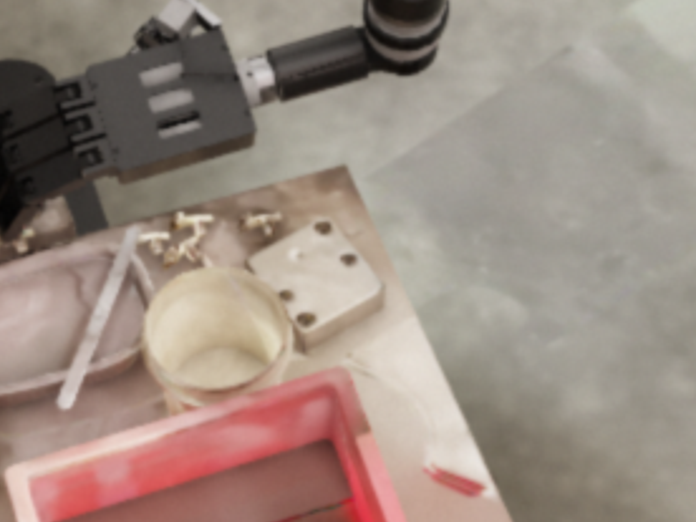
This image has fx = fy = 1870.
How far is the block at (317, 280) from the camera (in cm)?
178.5
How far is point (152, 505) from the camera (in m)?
1.620
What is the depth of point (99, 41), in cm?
305.3
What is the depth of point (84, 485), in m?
1.587
